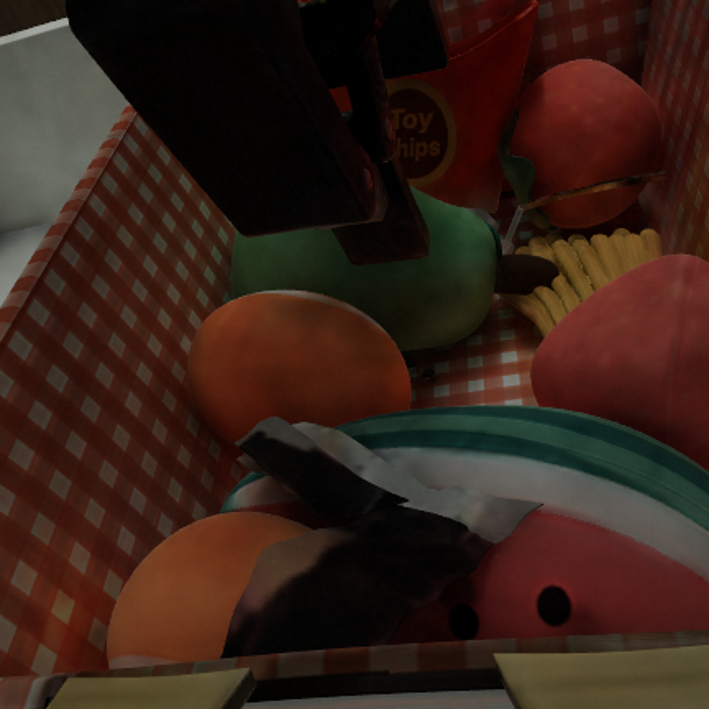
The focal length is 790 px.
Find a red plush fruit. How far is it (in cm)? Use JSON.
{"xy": [588, 145], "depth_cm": 24.8}
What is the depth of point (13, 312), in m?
0.166
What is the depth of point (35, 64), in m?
0.374
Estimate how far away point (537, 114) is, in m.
0.256
